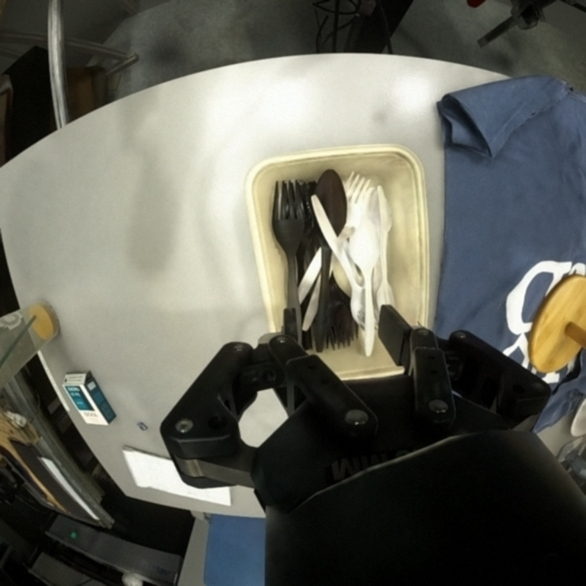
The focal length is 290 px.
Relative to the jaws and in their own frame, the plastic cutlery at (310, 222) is 0.8 centimeters left, 4.9 centimeters up and 9.8 centimeters forward.
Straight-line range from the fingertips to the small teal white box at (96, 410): 43.6 centimeters.
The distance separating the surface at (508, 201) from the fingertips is 26.2 centimeters.
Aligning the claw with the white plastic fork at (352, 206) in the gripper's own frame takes 3.2 centimeters right and 6.4 centimeters up.
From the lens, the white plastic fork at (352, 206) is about 25.5 centimeters away.
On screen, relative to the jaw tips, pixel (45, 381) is lower.
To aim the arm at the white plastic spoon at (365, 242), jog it 4.4 centimeters right and 3.1 centimeters up.
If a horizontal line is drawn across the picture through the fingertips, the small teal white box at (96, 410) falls below it.
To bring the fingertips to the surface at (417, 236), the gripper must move 8.6 centimeters right, 4.3 centimeters up and 7.7 centimeters forward.
